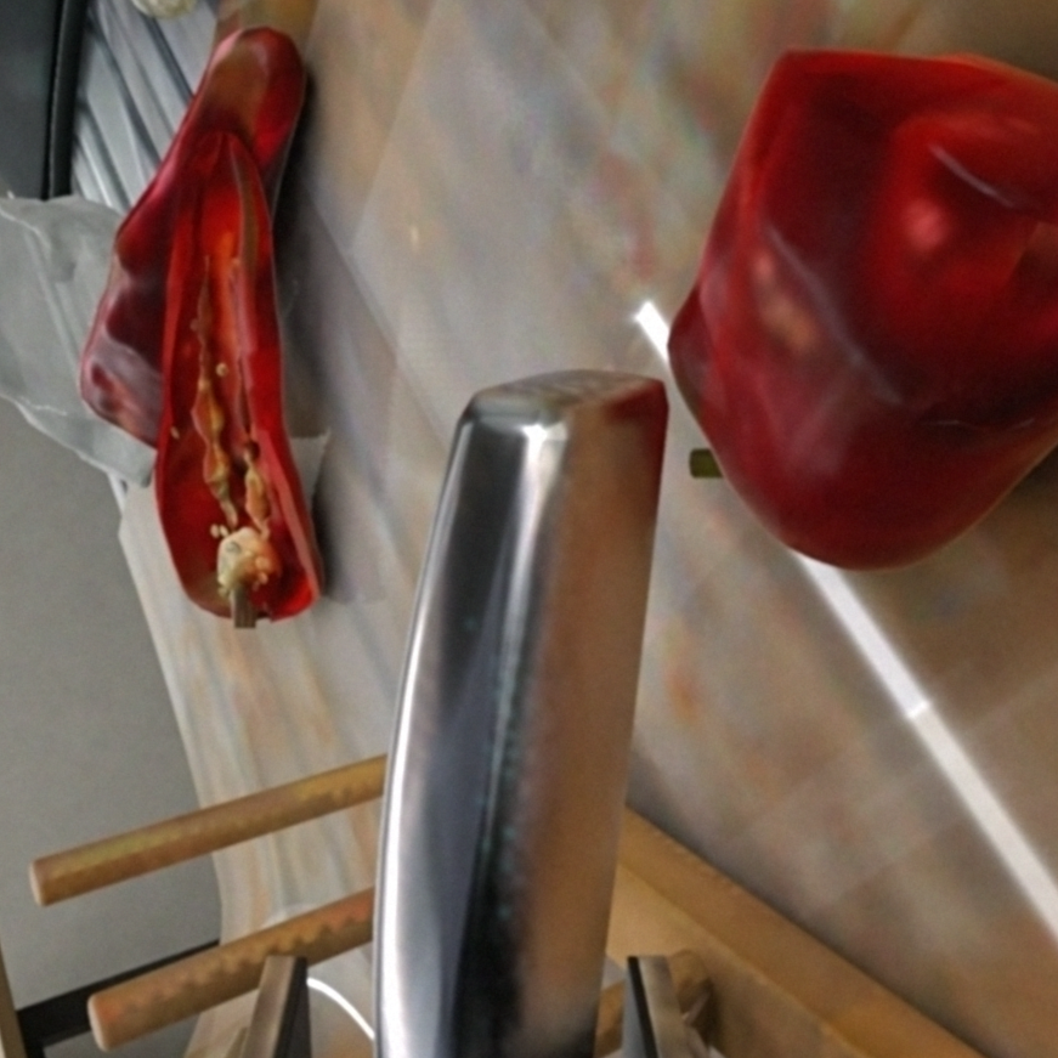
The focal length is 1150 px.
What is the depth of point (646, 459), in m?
0.11
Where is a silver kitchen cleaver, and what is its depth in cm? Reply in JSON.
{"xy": [553, 719], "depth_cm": 10.6}
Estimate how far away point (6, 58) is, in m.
0.51
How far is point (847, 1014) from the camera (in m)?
0.17
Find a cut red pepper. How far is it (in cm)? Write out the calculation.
Position in the image: (213, 535)
Opposite edges: (185, 178), (253, 629)
Span in the image = √((253 - 185)² + (629 - 178)²) = 456 px
Physical span ≈ 13.0 cm
Distance = focal length × physical span / span in the image = 1150 × 13.0 / 456 = 32.8 cm
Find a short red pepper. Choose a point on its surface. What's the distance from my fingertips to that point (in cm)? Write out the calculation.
Where the fingertips would meet: pixel (464, 1030), depth ≈ 14.9 cm
Short red pepper: pixel (867, 304), depth ≈ 11.6 cm
Ahead = object depth - fingertip depth = 11.6 - 14.9 = -3.3 cm
Right of the fingertips ≈ 4.1 cm
Down from the fingertips ≈ -8.8 cm
Distance = √(ahead² + right² + down²) = √((-3.3)² + 4.1² + (-8.8)²) = 10.3 cm
